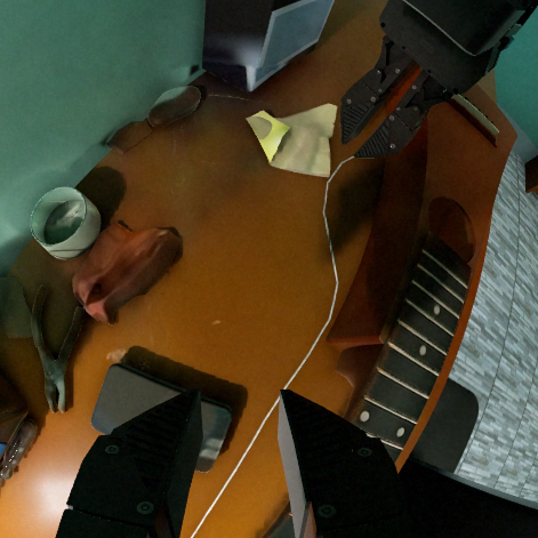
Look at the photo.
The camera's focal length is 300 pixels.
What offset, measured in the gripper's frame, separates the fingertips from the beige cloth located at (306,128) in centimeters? Right 7.2 cm; up 21.0 cm; forward 19.9 cm
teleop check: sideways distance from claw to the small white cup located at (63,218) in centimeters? Left 17.1 cm
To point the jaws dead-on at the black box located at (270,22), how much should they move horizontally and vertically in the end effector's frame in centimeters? Right 2.5 cm; up 28.8 cm
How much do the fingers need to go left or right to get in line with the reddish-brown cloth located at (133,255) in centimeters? Left 9.5 cm
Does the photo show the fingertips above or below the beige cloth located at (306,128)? Below
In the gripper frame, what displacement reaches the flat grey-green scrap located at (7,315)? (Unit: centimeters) Left 22.1 cm; up 1.3 cm; forward 9.2 cm
